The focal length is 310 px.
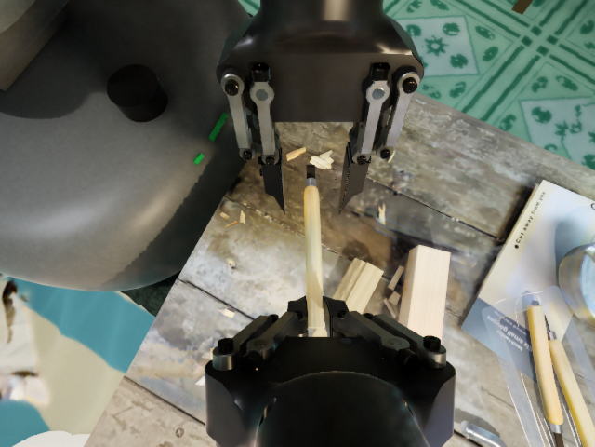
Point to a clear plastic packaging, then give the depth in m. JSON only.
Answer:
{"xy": [529, 410], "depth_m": 0.274}

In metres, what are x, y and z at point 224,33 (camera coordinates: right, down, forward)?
(-0.101, -0.263, 0.434)

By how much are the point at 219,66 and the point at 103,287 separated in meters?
0.418

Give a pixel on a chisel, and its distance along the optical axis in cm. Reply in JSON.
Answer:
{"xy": [310, 185], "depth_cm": 24.6}

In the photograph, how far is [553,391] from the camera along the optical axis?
0.285 m

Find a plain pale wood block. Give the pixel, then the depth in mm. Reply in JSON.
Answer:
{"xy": [430, 277], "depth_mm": 299}

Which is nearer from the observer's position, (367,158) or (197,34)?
(367,158)

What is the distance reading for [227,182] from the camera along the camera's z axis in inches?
18.23

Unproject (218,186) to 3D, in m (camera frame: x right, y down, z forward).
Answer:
(-0.113, -0.052, 0.445)

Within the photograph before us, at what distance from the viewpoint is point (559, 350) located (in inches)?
11.55

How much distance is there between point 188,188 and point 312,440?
37.6cm

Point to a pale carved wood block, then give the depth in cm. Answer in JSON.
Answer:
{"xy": [361, 284], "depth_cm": 30.4}

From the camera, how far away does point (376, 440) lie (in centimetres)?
6.5

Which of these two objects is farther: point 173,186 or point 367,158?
point 173,186

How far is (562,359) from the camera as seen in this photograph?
0.956 feet

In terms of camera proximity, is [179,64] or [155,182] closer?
[155,182]

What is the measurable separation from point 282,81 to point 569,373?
14.14 inches

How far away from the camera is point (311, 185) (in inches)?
9.70

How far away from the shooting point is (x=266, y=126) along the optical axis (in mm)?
154

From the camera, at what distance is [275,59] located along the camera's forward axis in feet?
0.440

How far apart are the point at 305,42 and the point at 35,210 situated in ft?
1.279
